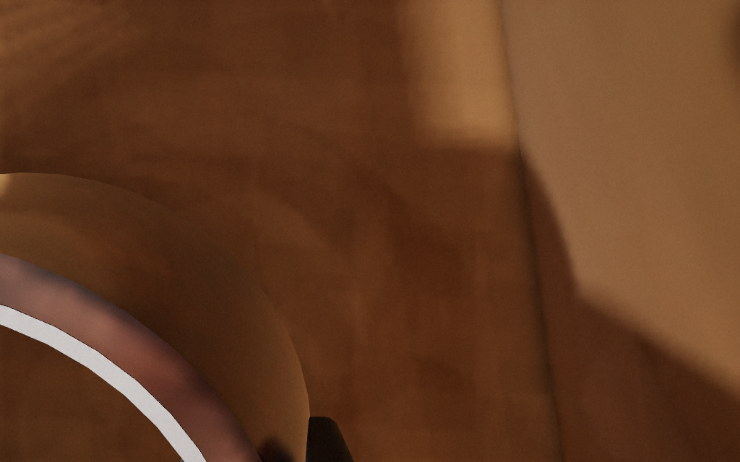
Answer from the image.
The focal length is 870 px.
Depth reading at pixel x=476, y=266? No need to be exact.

20 centimeters

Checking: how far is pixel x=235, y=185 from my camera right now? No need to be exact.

19 centimeters

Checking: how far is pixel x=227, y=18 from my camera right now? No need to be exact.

18 centimeters

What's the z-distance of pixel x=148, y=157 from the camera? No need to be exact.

18 centimeters

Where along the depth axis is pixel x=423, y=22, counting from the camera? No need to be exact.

18 centimeters

